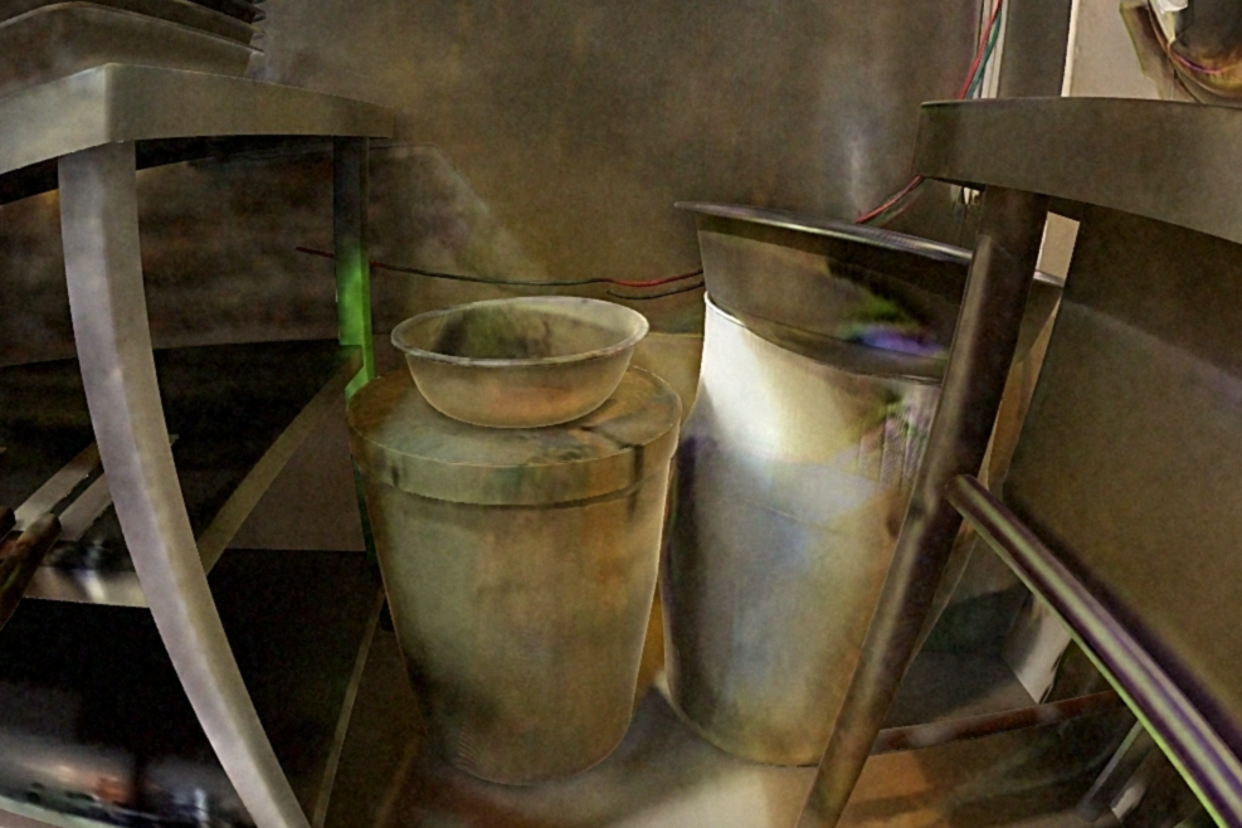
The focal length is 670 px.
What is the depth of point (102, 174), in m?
0.226
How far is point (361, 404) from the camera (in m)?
0.669
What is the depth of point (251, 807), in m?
0.469
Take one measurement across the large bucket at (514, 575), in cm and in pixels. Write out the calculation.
True size ≈ 30.7 cm
Edges: (382, 576), (658, 573)
Size in pixels = sqrt((658 - 382)^2 + (576 - 573)^2) = 276 px
